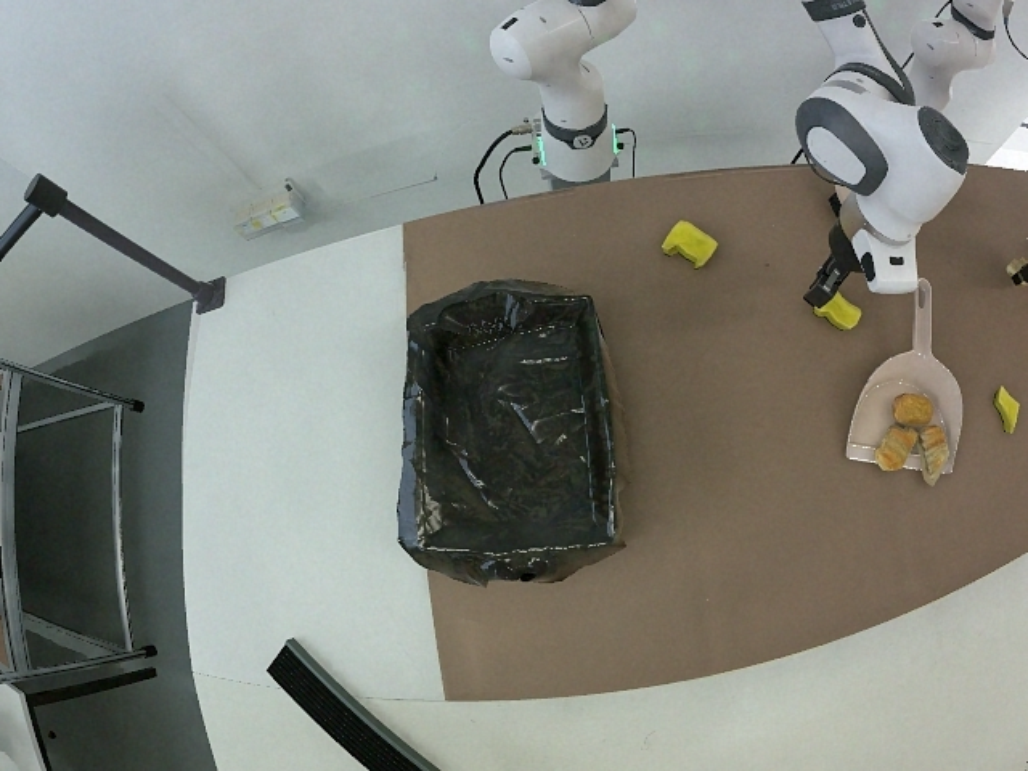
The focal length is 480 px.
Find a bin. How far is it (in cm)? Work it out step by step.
Pixel: (500, 487)
Opposite edges: (509, 581), (525, 279)
Size in pixels = sqrt((525 - 509)**2 + (581 - 279)**2) = 302 px
Physical size ~ 39.1 cm
Distance = focal length * physical size / size in pixels = 480 * 39.1 / 302 = 62.1 cm
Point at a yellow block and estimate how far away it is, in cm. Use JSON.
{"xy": [688, 244], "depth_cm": 69.0}
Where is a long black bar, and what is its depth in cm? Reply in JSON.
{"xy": [312, 680], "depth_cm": 62.8}
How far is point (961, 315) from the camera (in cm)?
60.2
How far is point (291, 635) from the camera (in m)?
0.68
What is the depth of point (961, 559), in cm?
51.4
